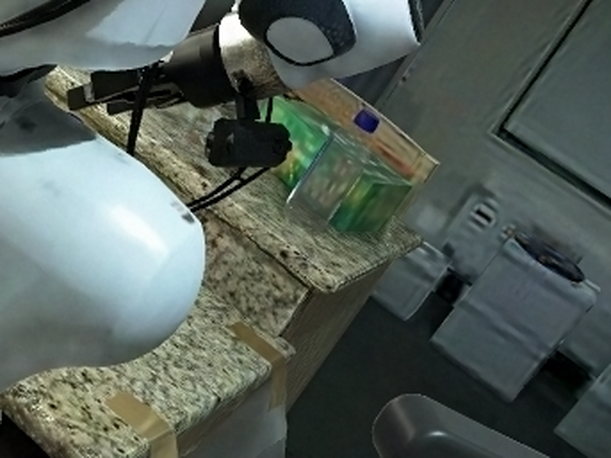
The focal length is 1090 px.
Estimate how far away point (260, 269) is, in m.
1.407
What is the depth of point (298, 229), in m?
1.457
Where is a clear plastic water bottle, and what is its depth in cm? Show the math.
Pixel: (337, 180)
Edge pixels: (298, 224), (362, 128)
Apparent size = √((362 − 298)² + (224 − 128)²) = 115 px
Real size ≈ 15.3 cm
Distance from the camera = focal length × real size ÷ apparent size = 1090 × 15.3 ÷ 115 = 145.0 cm
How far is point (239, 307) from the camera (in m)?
1.423
